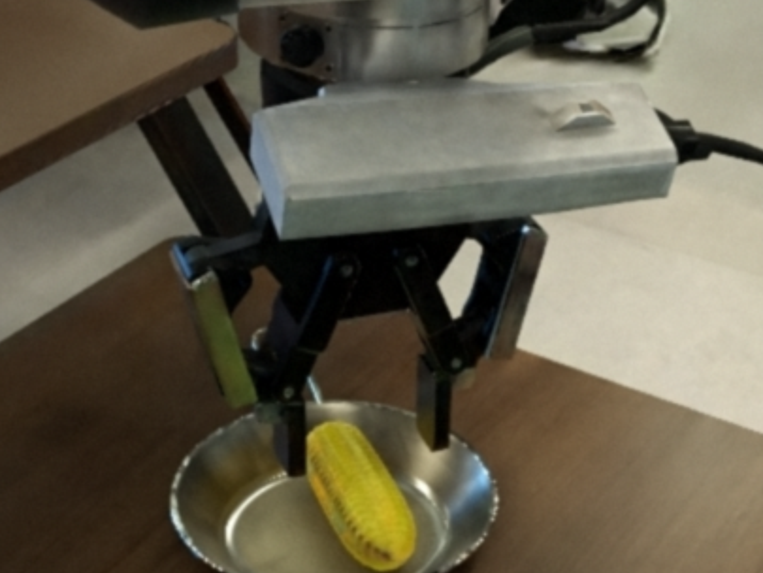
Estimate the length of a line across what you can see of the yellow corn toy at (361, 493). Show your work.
True span: about 3.1 cm
Edges: (328, 514), (391, 476)
Apparent span = sqrt((391 - 328)^2 + (514 - 476)^2) = 74 px
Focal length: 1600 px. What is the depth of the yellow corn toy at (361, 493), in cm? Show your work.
Distance = focal length * true span / apparent span = 1600 * 3.1 / 74 = 67.0 cm
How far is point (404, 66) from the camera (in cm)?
52.9
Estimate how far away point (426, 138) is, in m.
0.499
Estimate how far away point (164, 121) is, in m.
0.871
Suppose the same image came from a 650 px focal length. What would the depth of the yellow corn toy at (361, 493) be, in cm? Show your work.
Distance = focal length * true span / apparent span = 650 * 3.1 / 74 = 27.2 cm
